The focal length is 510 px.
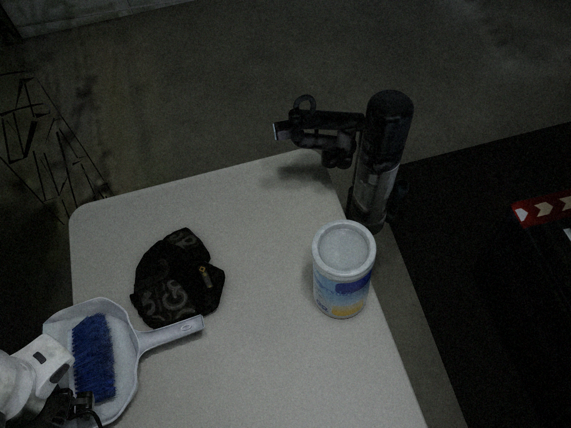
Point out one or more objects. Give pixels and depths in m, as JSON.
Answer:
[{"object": "black patterned gloves", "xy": [159, 300], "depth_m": 1.023}]

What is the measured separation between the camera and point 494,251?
171.8cm

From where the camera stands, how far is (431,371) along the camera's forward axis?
1.79 metres

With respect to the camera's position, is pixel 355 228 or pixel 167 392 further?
pixel 167 392

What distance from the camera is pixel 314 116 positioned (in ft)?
2.83

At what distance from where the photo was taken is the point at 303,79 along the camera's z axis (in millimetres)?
2538

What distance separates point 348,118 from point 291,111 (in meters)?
0.10

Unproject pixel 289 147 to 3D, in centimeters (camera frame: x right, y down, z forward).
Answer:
(1.6, -30.1, 232.8)

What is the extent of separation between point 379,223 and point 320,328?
0.30 metres

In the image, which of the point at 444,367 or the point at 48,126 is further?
the point at 48,126

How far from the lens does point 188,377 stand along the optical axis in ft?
3.18

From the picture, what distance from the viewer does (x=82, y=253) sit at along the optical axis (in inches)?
44.12

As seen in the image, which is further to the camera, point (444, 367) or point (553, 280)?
point (444, 367)

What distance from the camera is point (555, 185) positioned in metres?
2.12

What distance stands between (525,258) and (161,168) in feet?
5.05

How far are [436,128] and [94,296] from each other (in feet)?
5.76

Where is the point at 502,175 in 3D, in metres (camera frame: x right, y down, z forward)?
(0.920, -0.164, 2.165)

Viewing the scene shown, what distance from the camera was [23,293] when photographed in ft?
6.71
